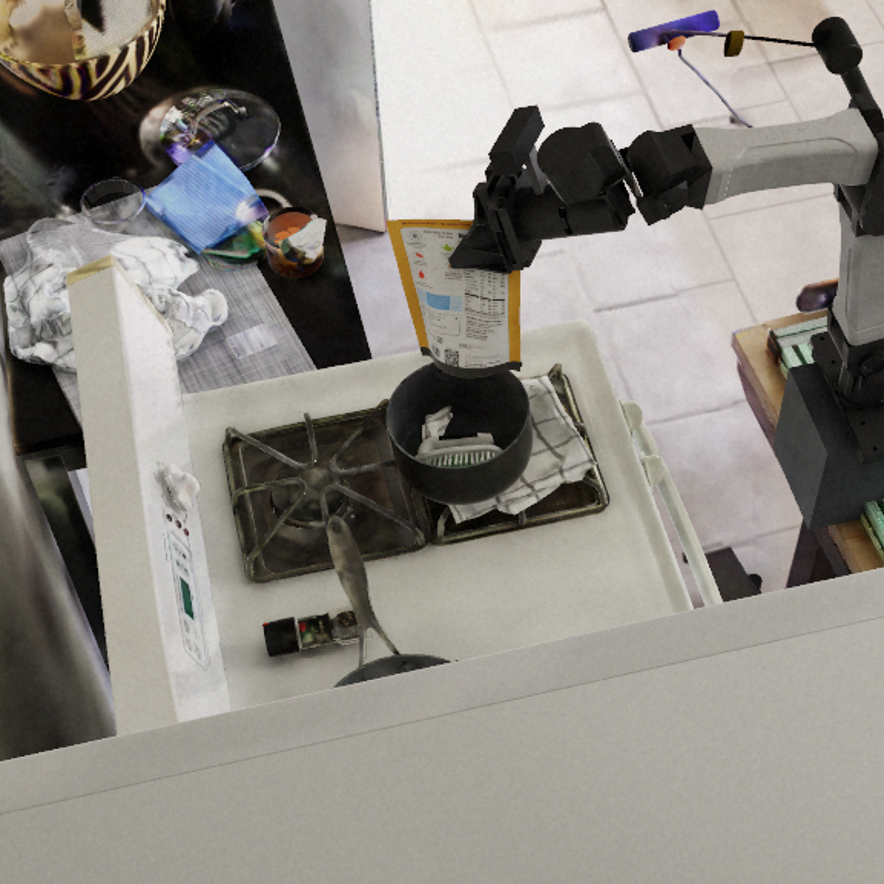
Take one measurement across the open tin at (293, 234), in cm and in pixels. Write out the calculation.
Physical span ≈ 10.3 cm
Endpoints: (293, 207), (293, 277)
Span in the image = 277 - 207 = 70 px
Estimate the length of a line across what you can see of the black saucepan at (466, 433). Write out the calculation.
Physical span ≈ 16.8 cm
Endpoints: (388, 433), (532, 433)
Span in the image = 532 - 388 = 144 px
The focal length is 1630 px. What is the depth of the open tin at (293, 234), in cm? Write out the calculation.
Distance from the camera = focal length × physical span / span in the image = 1630 × 10.3 / 70 = 239.8 cm
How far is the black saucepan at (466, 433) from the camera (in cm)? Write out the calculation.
Distance from the camera = focal length × physical span / span in the image = 1630 × 16.8 / 144 = 190.2 cm
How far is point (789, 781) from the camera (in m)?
1.059
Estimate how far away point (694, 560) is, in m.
2.049
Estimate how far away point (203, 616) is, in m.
1.661
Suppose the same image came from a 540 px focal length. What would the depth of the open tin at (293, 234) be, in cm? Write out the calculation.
Distance from the camera = focal length × physical span / span in the image = 540 × 10.3 / 70 = 79.5 cm
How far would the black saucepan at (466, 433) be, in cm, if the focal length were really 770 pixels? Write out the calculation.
Distance from the camera = focal length × physical span / span in the image = 770 × 16.8 / 144 = 89.8 cm
